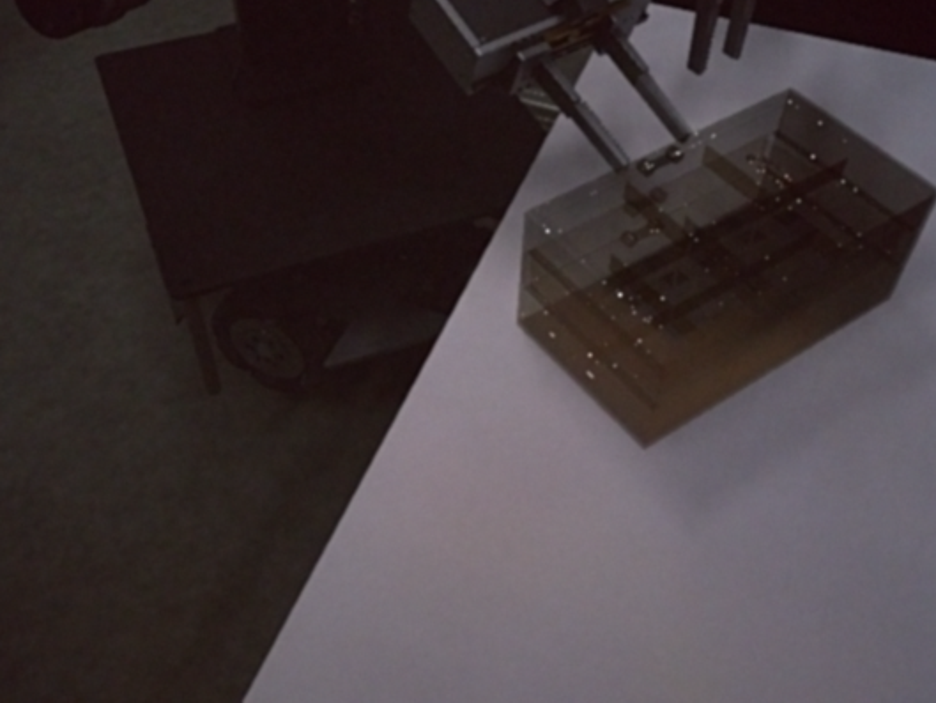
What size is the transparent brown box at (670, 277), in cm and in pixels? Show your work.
True size ≈ 25.9 cm
Endpoints: (547, 354), (881, 148)
Size in the image = √((881 - 547)² + (354 - 148)²) = 392 px
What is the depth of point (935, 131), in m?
0.856
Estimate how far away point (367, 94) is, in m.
1.335
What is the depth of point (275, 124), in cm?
129.1
